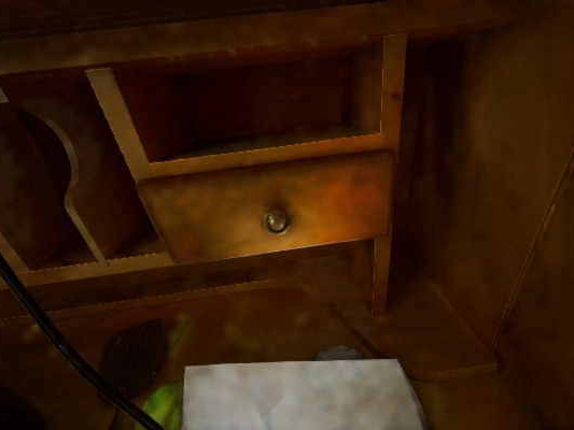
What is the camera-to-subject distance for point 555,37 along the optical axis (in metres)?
0.15

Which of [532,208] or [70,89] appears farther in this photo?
[70,89]

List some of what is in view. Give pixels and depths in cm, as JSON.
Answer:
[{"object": "spatula", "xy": [128, 380], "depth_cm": 30.2}]

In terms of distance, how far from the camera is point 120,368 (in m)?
0.31

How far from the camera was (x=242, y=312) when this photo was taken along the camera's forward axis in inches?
14.82

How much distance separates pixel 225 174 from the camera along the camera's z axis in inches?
7.87

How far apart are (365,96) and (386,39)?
55 mm

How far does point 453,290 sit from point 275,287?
25.8 centimetres

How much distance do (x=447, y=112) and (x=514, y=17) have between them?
10.6 cm

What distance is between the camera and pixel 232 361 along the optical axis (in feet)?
1.02

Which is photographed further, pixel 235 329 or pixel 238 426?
pixel 235 329

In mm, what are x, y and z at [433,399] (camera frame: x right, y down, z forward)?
(149, 188, 240)

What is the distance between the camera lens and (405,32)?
173 mm

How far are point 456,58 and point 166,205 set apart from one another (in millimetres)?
319

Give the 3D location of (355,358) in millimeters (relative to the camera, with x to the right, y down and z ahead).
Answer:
(80, 165, 276)

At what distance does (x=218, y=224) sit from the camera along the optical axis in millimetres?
216

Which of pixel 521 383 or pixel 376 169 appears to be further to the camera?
pixel 521 383

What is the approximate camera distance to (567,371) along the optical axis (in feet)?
0.59
